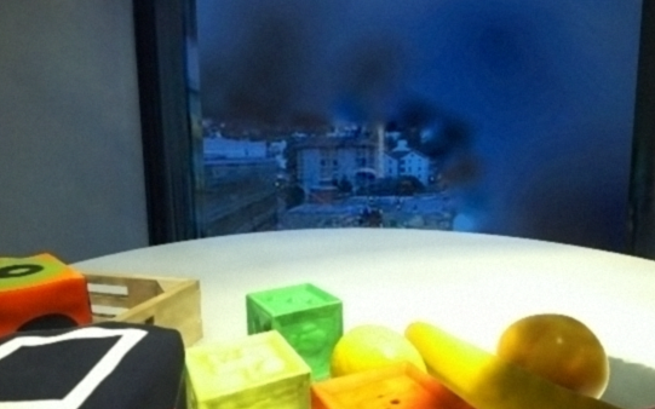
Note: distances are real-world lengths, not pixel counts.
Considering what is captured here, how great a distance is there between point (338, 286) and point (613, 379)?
283mm

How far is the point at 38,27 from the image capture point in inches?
35.25

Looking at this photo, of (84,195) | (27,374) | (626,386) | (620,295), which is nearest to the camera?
(27,374)

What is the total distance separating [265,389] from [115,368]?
0.228 feet

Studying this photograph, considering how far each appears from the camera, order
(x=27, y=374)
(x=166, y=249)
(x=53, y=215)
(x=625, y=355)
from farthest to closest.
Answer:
1. (x=53, y=215)
2. (x=166, y=249)
3. (x=625, y=355)
4. (x=27, y=374)

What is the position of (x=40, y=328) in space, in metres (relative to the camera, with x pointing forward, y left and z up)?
(0.258, 0.179, -0.077)

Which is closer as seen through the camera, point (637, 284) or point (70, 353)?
point (70, 353)

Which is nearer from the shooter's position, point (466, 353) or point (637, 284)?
point (466, 353)

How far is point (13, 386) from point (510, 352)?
0.787 feet

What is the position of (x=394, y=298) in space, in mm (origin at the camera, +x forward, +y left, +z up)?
(453, -73, -103)

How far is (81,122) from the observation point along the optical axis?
101.0cm

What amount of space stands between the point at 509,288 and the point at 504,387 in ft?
0.950

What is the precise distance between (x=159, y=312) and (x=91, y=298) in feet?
0.387

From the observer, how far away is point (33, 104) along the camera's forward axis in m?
0.884

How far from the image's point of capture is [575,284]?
0.491m

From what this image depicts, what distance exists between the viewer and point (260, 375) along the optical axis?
0.649 ft

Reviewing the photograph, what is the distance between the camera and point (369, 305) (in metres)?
0.432

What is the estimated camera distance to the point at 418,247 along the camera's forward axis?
70.5cm

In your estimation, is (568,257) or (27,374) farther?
(568,257)

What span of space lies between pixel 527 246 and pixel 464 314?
363mm

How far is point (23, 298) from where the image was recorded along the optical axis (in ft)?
0.814

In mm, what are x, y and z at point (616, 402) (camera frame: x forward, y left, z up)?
(257, -180, -123)

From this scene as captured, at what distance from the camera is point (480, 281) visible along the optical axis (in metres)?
0.510
